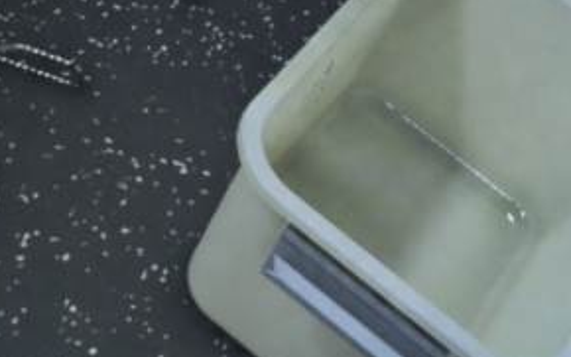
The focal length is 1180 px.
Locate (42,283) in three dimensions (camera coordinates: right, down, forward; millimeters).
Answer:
(-133, 57, 641)

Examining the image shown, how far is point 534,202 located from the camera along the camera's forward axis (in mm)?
807

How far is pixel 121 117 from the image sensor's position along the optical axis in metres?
0.731

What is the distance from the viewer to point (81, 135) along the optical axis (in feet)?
2.330

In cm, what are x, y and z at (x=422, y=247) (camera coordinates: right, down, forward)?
(8.7, 4.4, 76.5)

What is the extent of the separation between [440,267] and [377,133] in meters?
0.105

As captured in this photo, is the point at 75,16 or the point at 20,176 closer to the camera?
the point at 20,176

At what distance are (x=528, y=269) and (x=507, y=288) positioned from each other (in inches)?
0.74

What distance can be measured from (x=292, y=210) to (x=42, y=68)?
0.253 metres

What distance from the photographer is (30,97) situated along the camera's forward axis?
0.710 metres

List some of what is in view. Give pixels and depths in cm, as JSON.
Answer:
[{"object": "cream bin", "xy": [331, 229], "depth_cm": 54.7}]

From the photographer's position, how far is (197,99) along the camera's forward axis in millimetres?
765

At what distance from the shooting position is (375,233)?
0.755 metres

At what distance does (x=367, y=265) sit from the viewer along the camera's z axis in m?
0.543

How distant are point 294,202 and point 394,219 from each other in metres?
0.232

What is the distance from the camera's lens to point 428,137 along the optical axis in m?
0.818
